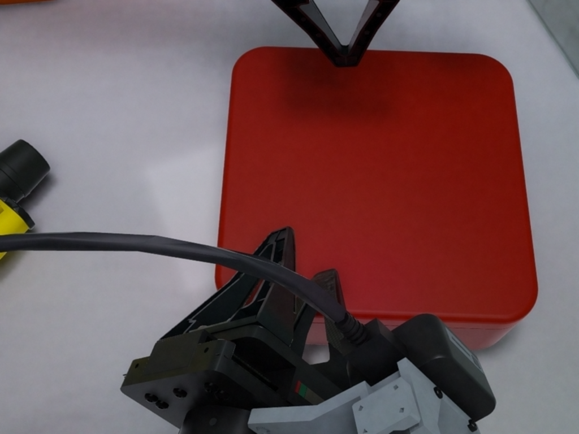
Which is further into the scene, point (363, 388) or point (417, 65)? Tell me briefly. Point (417, 65) lies farther out.
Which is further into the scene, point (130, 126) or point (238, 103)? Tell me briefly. Point (130, 126) lies farther out.
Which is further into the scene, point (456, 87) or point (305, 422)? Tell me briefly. Point (456, 87) lies farther out.
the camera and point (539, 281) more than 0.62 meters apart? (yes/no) No
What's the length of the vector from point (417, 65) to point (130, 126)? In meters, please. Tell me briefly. I get 0.207 meters.
